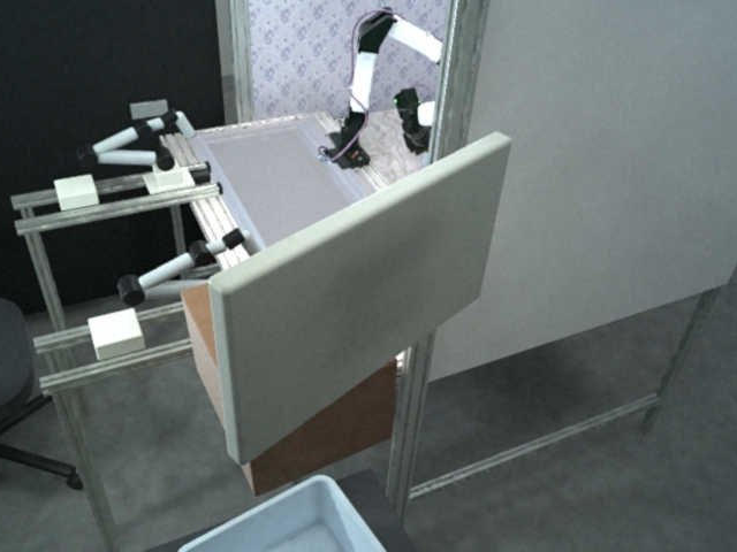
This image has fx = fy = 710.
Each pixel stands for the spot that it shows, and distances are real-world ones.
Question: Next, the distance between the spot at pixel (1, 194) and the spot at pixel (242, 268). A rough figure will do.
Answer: 1.9 m

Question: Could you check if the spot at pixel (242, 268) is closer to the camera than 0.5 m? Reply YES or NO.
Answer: NO

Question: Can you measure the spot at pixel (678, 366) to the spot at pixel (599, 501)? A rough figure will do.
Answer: 0.5 m

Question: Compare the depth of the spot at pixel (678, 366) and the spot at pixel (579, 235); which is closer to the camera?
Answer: the spot at pixel (579, 235)

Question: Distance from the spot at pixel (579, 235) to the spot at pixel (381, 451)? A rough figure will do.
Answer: 1.1 m

